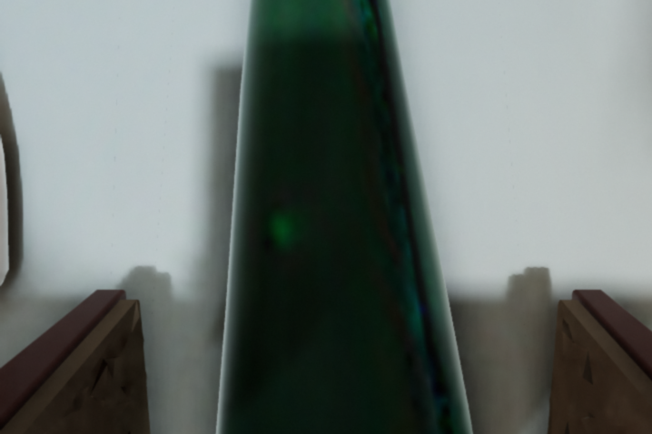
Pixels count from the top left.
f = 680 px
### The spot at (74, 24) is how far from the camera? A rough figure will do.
11 cm

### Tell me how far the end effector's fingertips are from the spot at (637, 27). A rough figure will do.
7 cm

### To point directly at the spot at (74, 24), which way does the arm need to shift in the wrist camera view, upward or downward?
up

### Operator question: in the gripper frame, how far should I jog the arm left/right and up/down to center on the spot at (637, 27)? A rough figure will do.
right: 5 cm; up: 4 cm

